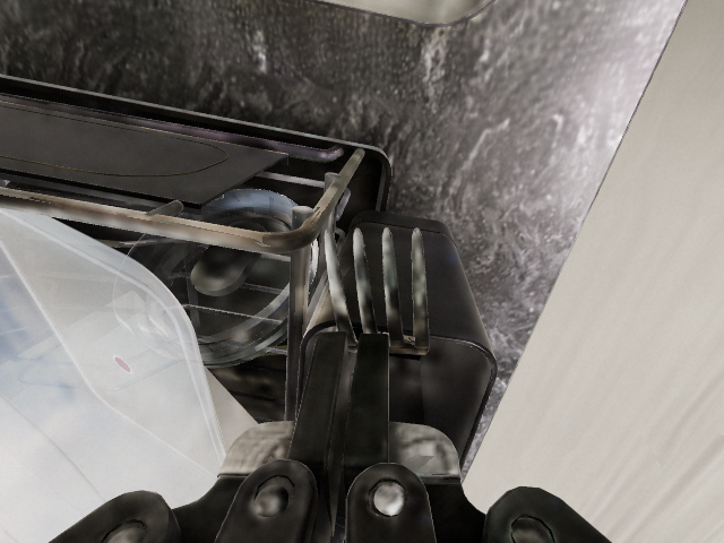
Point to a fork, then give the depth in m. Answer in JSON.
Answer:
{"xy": [390, 276], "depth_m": 0.090}

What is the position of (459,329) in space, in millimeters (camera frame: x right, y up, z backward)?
(29, -17, -114)

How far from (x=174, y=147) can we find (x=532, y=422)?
163.2 centimetres

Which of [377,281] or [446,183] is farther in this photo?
[446,183]

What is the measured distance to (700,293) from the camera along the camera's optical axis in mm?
1134

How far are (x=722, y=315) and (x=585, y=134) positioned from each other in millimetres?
1391

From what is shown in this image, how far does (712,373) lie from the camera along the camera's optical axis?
1.259 meters

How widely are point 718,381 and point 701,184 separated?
744 millimetres

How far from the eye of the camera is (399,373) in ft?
0.766

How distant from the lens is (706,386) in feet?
4.216

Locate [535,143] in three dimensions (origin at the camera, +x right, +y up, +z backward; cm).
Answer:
(10.4, 7.7, -22.5)

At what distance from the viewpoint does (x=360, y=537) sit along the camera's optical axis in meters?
0.050

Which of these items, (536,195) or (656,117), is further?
(656,117)

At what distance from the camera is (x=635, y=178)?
39.84 inches

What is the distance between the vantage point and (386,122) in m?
0.232

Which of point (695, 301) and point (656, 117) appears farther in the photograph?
point (695, 301)

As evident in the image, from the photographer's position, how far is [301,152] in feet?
0.603

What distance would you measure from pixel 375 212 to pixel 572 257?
1.130 m
